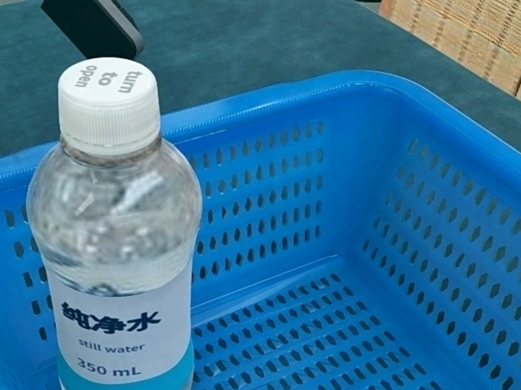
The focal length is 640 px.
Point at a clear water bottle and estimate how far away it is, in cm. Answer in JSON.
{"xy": [146, 226], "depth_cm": 20.0}
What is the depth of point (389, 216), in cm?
35.0
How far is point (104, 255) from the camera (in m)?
0.200
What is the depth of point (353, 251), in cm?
37.8
